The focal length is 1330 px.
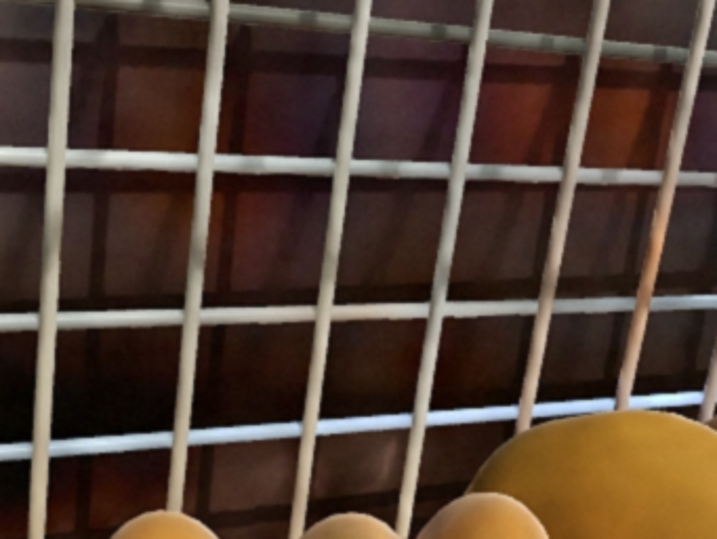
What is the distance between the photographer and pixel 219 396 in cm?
30.1

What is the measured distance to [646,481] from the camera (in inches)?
10.44

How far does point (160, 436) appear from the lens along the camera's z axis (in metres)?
0.252

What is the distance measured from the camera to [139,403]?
29.1 cm

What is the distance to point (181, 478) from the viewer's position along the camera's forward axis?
254 millimetres

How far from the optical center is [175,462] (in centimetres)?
25.3

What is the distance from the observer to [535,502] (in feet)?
0.921

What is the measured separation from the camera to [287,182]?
11.60 inches

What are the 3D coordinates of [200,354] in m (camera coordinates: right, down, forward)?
(-0.035, 0.019, 0.296)

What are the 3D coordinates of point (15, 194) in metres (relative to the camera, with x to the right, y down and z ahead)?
(-0.069, -0.015, 0.265)

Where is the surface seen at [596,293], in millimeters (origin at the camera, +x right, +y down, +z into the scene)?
(60, 7, 346)

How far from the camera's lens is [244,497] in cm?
31.2
